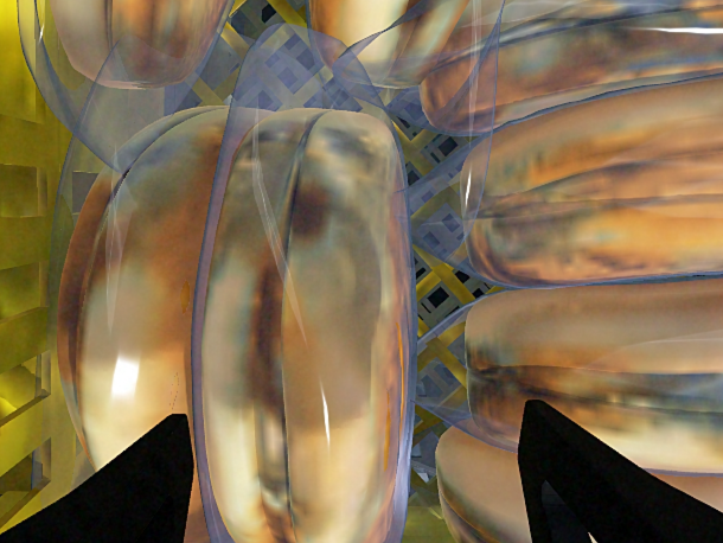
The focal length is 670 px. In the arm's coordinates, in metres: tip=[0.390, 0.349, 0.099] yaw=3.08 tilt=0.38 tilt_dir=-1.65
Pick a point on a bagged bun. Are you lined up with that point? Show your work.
Bagged bun: at (295, 508)
Spot straight below the gripper: (352, 386)
Offset right in the picture ≈ -0.012 m
Offset up in the picture ≈ -0.030 m
Picture right, in the arm's axes = (cos(yaw), sin(yaw)) = (cos(3.08), sin(3.08)) = (-0.998, 0.062)
Picture up, in the arm's axes = (-sin(yaw), cos(yaw)) = (-0.062, -0.998)
Move = offset right × picture right + offset up × picture up = -0.012 × (-0.998, 0.062) + (-0.030) × (-0.062, -0.998) = (0.014, 0.029) m
New position = tip + move = (0.390, 0.349) + (0.014, 0.029) = (0.404, 0.378) m
Distance to move = √(0.014² + 0.029²) = 0.032 m
Lined up (within 0.02 m)? 0.032 ≥ 0.02, so no
